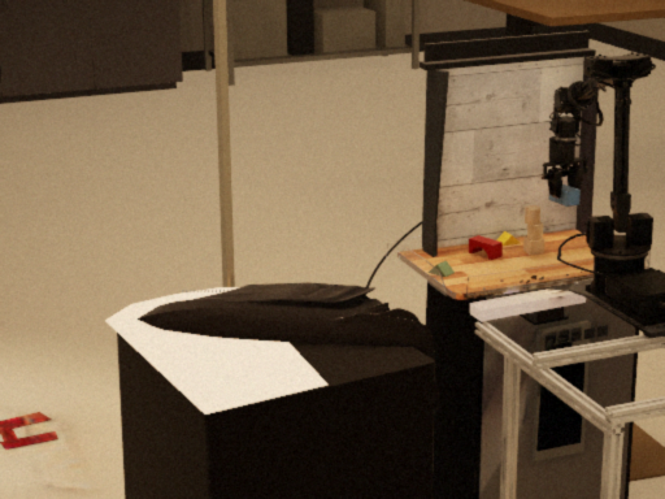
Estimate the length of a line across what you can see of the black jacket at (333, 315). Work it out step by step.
True size ~ 45.0 cm
Endpoints: (181, 300), (425, 325)
Size in the image = sqrt((425 - 181)**2 + (325 - 300)**2) = 245 px
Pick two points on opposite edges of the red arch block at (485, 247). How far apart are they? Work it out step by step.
True size ~ 6.6 cm
Endpoints: (469, 243), (502, 252)
Size in the image = sqrt((502 - 469)**2 + (252 - 243)**2) = 34 px
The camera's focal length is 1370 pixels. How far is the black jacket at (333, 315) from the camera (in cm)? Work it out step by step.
Distance from the camera = focal length * true size / size in the image = 1370 * 45.0 / 245 = 251.6 cm
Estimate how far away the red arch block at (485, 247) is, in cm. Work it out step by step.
Distance from the camera = focal length * true size / size in the image = 1370 * 6.6 / 34 = 265.9 cm
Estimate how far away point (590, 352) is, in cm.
212.7
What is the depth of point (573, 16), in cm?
410.2
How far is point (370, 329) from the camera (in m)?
2.320
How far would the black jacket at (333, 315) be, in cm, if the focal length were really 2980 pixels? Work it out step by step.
Distance from the camera = focal length * true size / size in the image = 2980 * 45.0 / 245 = 547.3 cm
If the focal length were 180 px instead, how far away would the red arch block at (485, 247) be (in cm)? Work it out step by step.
Distance from the camera = focal length * true size / size in the image = 180 * 6.6 / 34 = 34.9 cm
